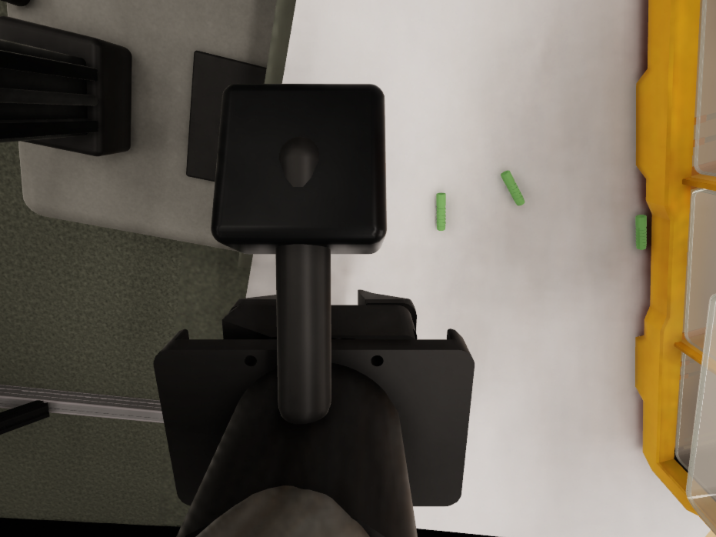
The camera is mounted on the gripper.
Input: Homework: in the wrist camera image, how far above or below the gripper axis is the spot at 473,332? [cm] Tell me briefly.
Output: Just 4.5 centimetres down.
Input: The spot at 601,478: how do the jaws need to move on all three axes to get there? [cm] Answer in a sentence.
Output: The spot at 601,478 is 23.9 centimetres right, 20.7 centimetres down and 5.4 centimetres forward.
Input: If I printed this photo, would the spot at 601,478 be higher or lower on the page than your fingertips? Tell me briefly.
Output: In the photo, the spot at 601,478 appears lower than the fingertips.
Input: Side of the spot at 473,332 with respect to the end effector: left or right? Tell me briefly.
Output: Right, as far as I can tell.
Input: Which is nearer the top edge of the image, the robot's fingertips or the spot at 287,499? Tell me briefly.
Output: The robot's fingertips are nearer the top of the image than the spot at 287,499.
